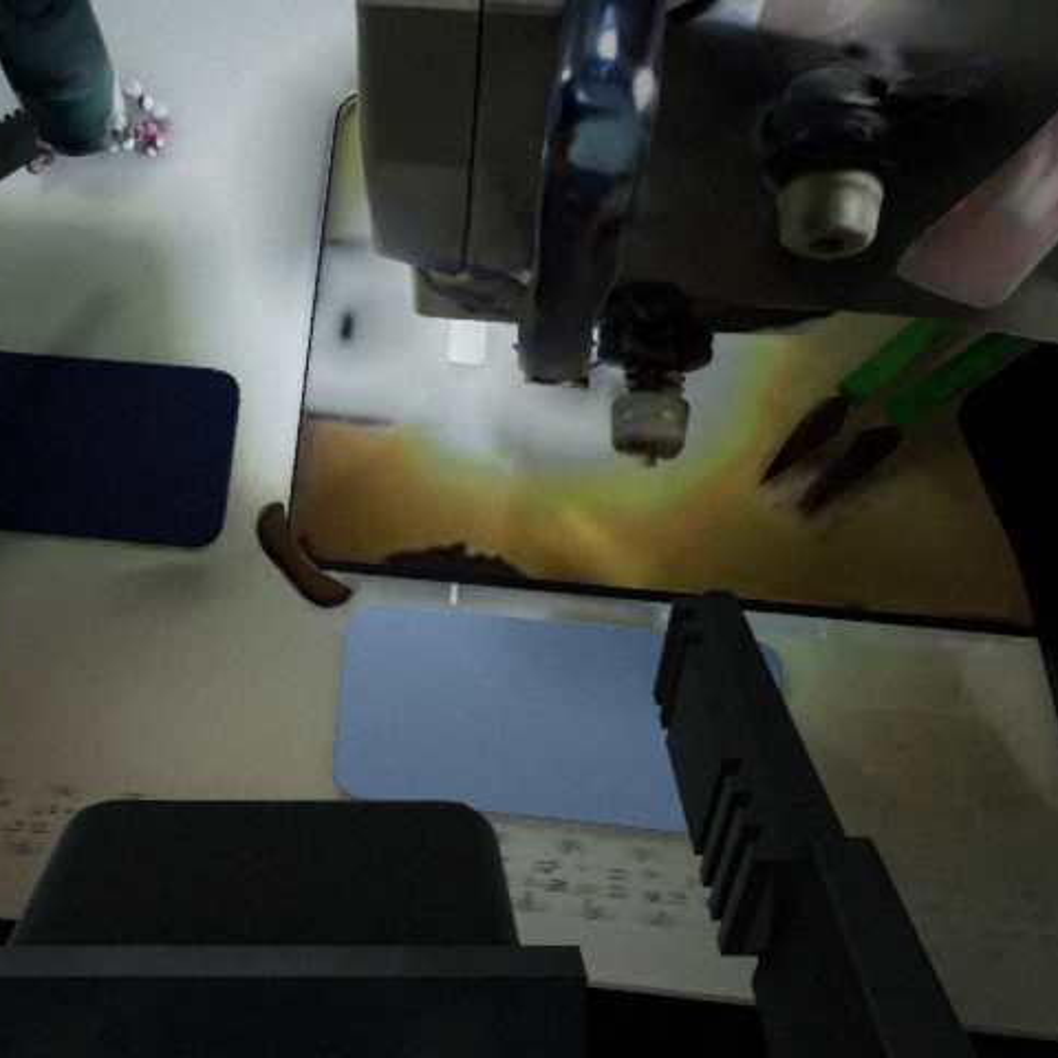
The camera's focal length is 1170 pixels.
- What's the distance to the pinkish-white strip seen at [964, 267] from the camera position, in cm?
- around 20.7 centimetres
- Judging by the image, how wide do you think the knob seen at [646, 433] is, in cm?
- around 1.8 centimetres
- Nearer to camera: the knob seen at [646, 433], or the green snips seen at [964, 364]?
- the knob
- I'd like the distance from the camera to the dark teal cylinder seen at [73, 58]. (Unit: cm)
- around 39.9 centimetres
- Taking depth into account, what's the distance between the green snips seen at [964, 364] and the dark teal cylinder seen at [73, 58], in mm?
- around 326 millimetres
